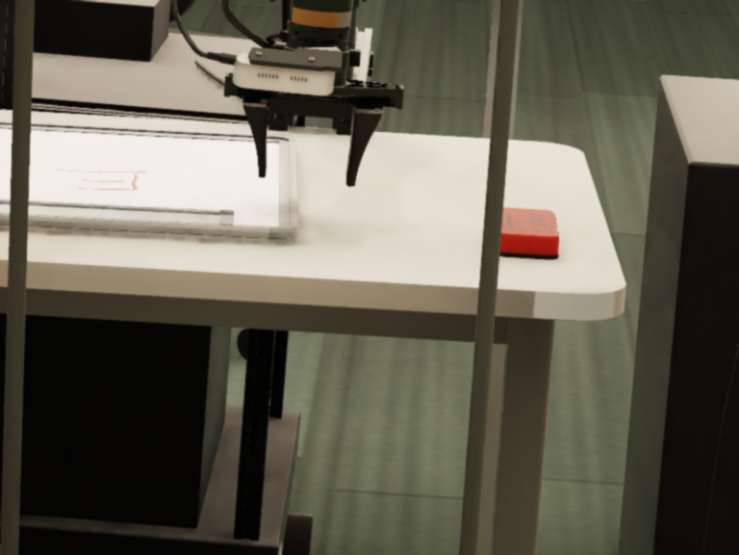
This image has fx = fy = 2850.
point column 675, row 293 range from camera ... 3.38 m
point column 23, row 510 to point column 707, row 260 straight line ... 0.86 m
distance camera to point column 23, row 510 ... 3.38 m
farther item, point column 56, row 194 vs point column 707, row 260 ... Point column 707, row 260
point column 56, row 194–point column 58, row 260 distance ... 0.20 m
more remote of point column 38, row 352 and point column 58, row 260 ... Point column 38, row 352
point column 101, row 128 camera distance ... 2.92 m
